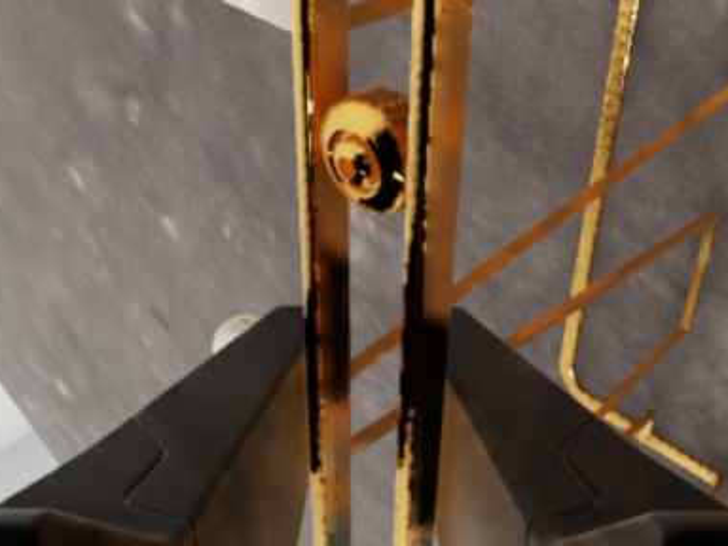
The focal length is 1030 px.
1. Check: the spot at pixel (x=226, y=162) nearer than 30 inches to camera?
Yes.
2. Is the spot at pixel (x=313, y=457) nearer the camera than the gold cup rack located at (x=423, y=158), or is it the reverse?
The gold cup rack located at (x=423, y=158).
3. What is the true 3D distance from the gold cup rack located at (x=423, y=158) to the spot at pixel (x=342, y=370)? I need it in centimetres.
~3.5 centimetres.
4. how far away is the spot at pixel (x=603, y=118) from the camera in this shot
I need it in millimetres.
~285 millimetres.
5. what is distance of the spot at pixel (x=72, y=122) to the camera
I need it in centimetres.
~53.3 centimetres.
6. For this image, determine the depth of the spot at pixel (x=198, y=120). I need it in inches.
~17.5 inches.
